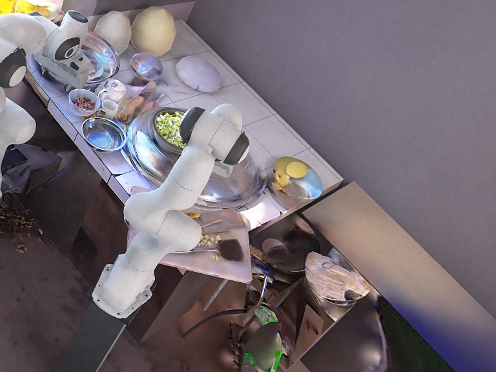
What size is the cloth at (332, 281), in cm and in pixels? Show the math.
Actual span ≈ 27.9 cm
Endpoints: (304, 267), (362, 297)
Span in the image = sqrt((362 - 304)^2 + (297 - 267)^2) = 65 px
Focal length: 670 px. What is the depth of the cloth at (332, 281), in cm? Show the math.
Depth = focal length * actual span / span in the image = 670 * 27.9 / 65 = 287.6 cm
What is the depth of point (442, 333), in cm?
287.0
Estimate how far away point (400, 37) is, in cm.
297.7
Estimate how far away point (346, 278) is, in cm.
285.2
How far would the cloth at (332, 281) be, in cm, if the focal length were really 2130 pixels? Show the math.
Depth = focal length * actual span / span in the image = 2130 * 27.9 / 65 = 914.3 cm
